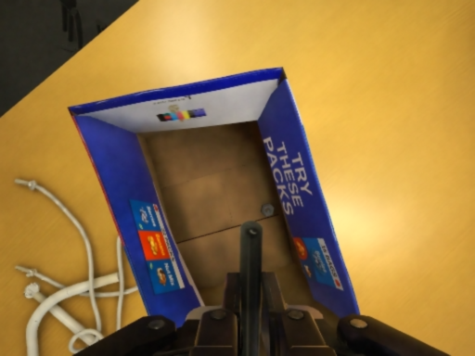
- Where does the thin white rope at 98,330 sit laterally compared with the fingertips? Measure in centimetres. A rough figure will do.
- left: 20 centimetres
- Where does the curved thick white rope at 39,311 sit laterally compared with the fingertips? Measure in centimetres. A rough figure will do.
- left: 27 centimetres
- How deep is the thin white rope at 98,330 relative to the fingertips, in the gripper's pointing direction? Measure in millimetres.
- ~290 millimetres
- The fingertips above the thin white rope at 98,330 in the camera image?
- yes
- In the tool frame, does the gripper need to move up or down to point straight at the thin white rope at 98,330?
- down
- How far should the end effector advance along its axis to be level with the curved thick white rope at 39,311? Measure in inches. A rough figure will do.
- ~11 inches
